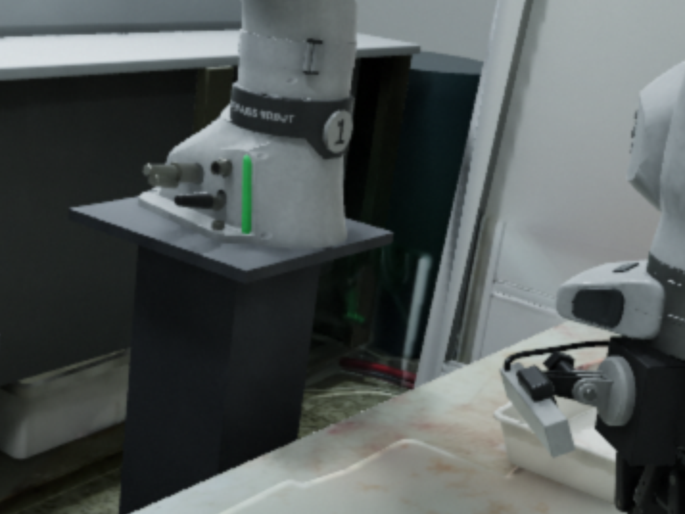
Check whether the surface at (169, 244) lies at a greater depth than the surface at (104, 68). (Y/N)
N
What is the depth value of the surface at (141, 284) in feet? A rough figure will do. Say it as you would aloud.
Four feet
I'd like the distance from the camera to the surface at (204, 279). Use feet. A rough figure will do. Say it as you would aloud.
Four feet
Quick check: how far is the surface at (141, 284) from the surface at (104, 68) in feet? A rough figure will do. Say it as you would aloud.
Four feet
